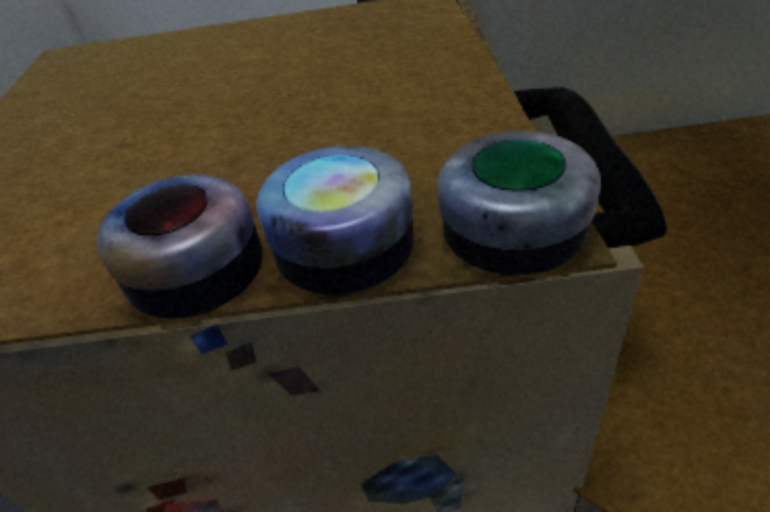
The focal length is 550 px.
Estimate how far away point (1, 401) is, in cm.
29.2
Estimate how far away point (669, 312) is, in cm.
49.9
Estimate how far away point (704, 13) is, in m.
0.597
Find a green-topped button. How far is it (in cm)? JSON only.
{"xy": [479, 207], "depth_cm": 23.3}
